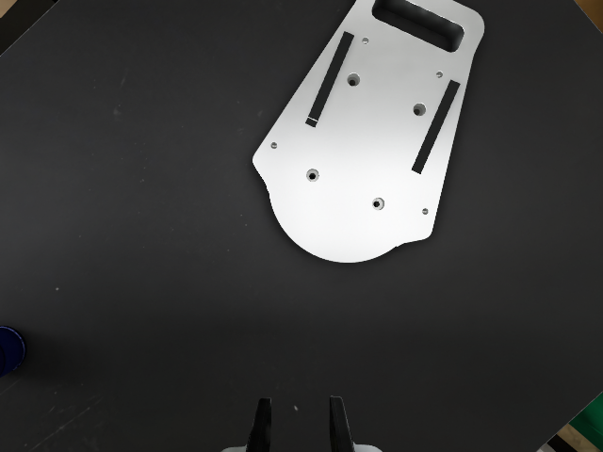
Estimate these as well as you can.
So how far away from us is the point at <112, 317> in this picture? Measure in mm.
279 millimeters.

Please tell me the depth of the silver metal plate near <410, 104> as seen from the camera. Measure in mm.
259 millimeters.

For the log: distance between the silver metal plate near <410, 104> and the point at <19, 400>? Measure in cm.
50.4 centimeters.

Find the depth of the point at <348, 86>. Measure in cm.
25.7 centimeters.

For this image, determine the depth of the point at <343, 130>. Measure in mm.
258 millimeters.

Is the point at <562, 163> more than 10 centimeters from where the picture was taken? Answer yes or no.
Yes.

